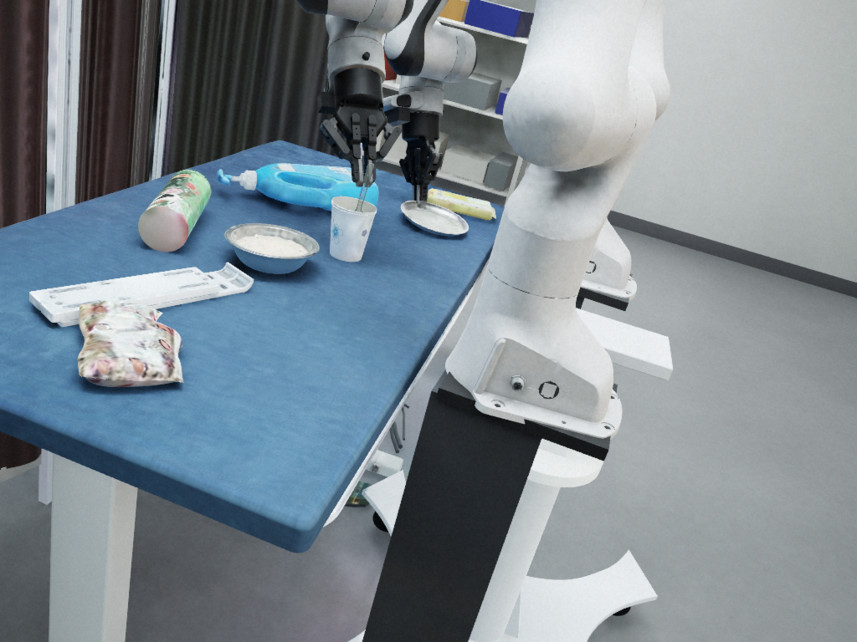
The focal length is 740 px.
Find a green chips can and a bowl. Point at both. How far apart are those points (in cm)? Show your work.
Green chips can: at (192, 191), depth: about 110.8 cm
Bowl: at (274, 262), depth: about 103.2 cm
Gap in the image plane: about 18.1 cm
Depth gap = 110.8 - 103.2 = 7.6 cm
Total distance = sqrt(gap in the image plane^2 + depth gap^2) = sqrt(18.1^2 + 7.6^2) = 19.6 cm
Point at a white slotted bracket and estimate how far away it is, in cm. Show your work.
Location: (191, 287)
Edge pixels: (39, 310), (252, 278)
Size in the image = sqrt((252 - 39)^2 + (310 - 278)^2) = 215 px
Actual size: about 27.2 cm
Distance from the camera = focal length * actual size / size in the image = 740 * 27.2 / 215 = 93.6 cm
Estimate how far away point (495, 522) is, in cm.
91.4
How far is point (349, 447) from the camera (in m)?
0.732
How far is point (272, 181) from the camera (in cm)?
129.7
